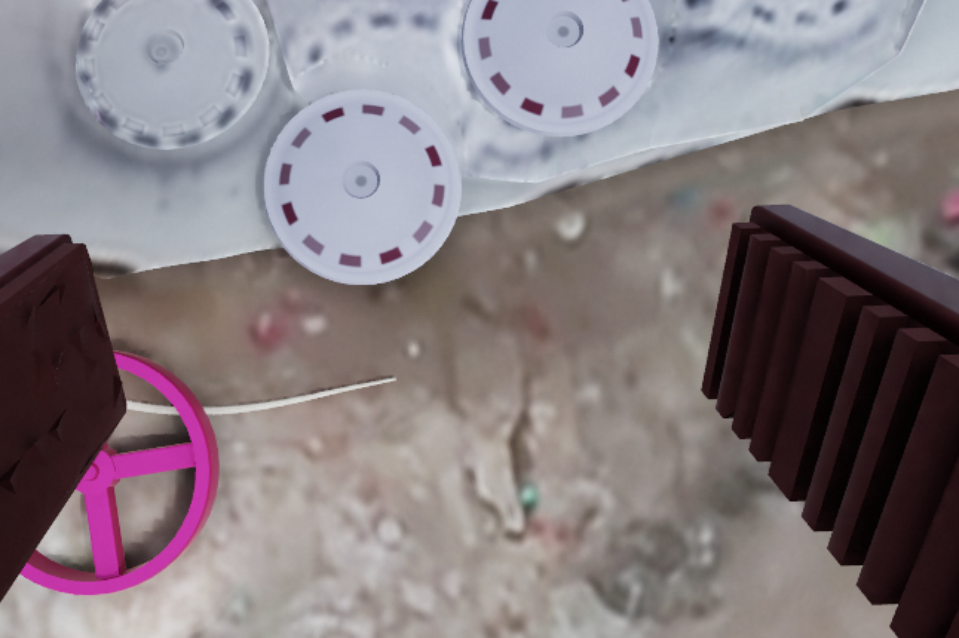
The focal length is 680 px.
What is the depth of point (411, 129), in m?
0.18
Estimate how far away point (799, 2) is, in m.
0.19
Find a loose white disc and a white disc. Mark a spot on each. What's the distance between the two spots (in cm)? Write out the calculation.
Loose white disc: at (195, 67), depth ~ 17.8 cm
White disc: at (367, 181), depth ~ 17.7 cm
Offset in the image plane ~ 5.4 cm
Depth offset = 17.8 - 17.7 = 0.1 cm
Distance = sqrt(offset in the image plane**2 + depth offset**2) = sqrt(5.4**2 + 0.1**2) = 5.4 cm
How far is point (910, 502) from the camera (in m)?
0.05
